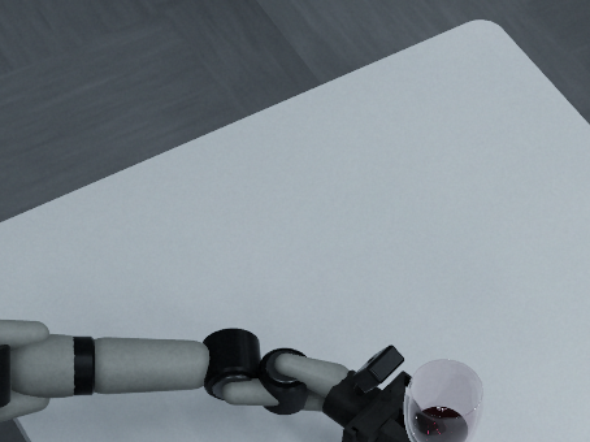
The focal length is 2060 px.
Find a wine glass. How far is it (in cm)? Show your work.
Position in the image: (442, 403)
Edge pixels: (404, 396), (480, 422)
Apparent size = √((480 − 404)² + (422 − 396)²) = 80 px
Physical size ≈ 8.0 cm
Depth = focal length × physical size ÷ apparent size = 2060 × 8.0 ÷ 80 = 206.0 cm
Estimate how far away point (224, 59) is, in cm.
379.5
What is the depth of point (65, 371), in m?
2.183
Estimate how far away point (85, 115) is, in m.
3.729
